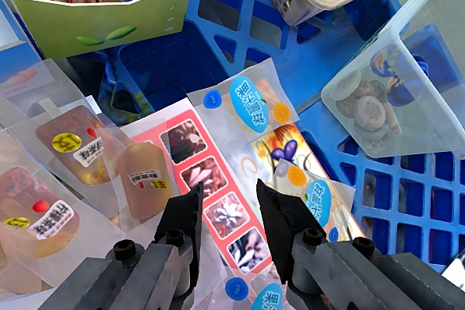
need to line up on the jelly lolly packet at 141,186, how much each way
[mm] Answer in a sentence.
The horizontal and vertical correction to target the jelly lolly packet at 141,186 is 60 mm to the left and 16 mm down.
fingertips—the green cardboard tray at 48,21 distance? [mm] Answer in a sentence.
The Euclidean distance from the gripper fingertips to the green cardboard tray at 48,21 is 190 mm.
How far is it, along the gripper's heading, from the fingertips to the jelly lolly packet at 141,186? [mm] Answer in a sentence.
Along the tool axis, the jelly lolly packet at 141,186 sits beyond the tool tip by 35 mm.
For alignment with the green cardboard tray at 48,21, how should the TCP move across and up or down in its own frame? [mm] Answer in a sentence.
In the gripper's own frame, pointing the fingers straight at the green cardboard tray at 48,21 calls for a shift of 133 mm to the left and 95 mm up.
